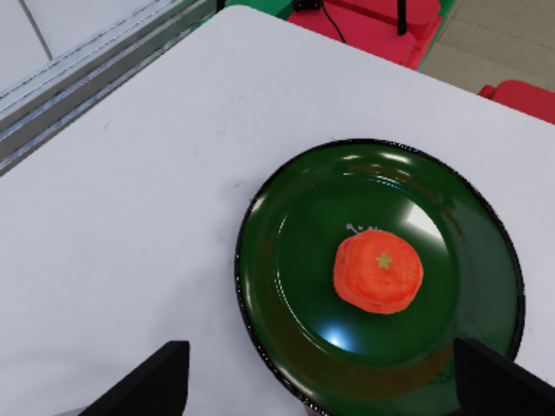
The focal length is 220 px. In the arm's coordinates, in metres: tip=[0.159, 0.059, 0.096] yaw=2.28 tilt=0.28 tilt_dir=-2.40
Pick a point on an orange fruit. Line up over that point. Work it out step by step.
Orange fruit: at (362, 272)
Going straight down, the gripper lands at: (312, 320)
Gap right in the image ≈ 0.033 m
Gap up in the image ≈ 0.034 m
Image right, in the arm's axes = (cos(yaw), sin(yaw)) = (cos(2.28), sin(2.28)) = (-0.651, 0.759)
Image up, in the arm's axes = (-sin(yaw), cos(yaw)) = (-0.759, -0.651)
Move = gap right · image right + gap up · image up = 0.033 · (-0.651, 0.759) + 0.034 · (-0.759, -0.651) = (-0.047, 0.003) m
New position = tip + move = (0.159, 0.059) + (-0.047, 0.003) = (0.112, 0.062) m
Length of the move = √((-0.047)² + 0.003²) = 0.047 m
Lined up before the move (within 0.02 m)? 0.047 ≥ 0.02, so no
